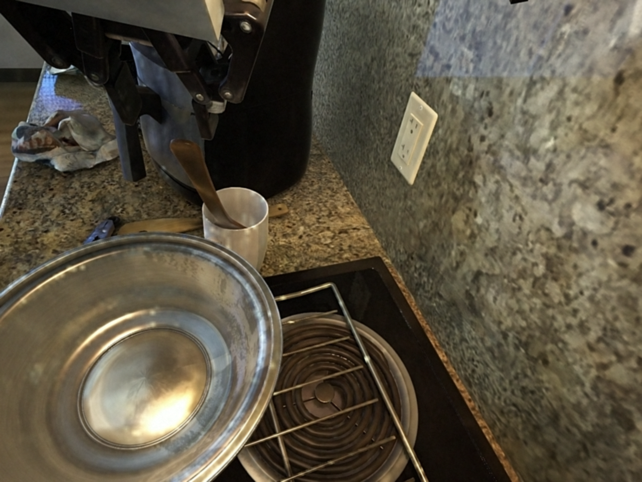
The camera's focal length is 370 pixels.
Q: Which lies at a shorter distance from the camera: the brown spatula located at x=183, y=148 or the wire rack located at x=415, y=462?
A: It's the brown spatula.
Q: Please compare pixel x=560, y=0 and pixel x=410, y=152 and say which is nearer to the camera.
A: Pixel x=560, y=0 is nearer.
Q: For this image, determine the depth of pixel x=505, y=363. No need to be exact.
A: Depth: 43 cm.
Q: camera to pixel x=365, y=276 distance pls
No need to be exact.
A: It's 60 cm away.
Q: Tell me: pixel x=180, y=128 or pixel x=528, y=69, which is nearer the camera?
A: It's pixel x=528, y=69.
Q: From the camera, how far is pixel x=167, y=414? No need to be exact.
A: Its depth is about 32 cm.
